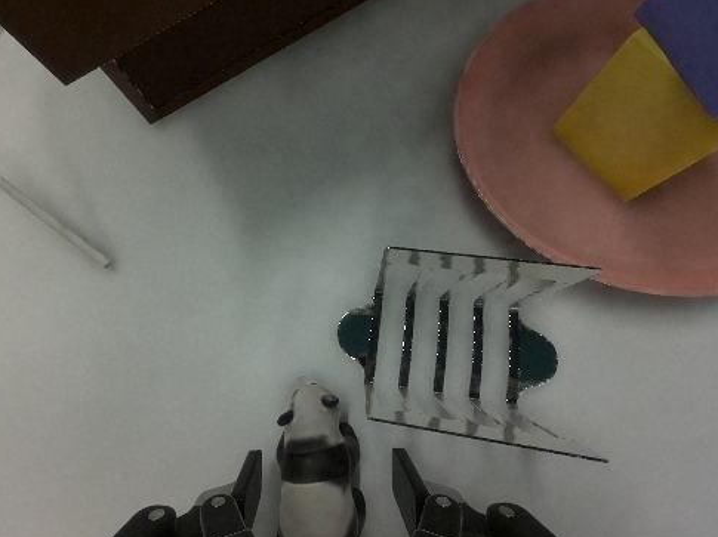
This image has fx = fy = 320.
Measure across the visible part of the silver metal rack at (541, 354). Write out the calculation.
True size ≈ 6.8 cm
Opposite edges: (469, 437), (487, 256)
Apparent size = √((487 - 469)² + (437 - 256)²) = 182 px
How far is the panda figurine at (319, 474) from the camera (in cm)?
14.9
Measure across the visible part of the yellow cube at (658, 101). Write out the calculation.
True size ≈ 5.9 cm
Opposite edges: (612, 57), (711, 153)
Apparent size = √((711 - 612)² + (153 - 57)²) = 138 px
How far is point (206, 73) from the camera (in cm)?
22.9
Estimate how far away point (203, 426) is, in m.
0.187
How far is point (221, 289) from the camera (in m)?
0.205
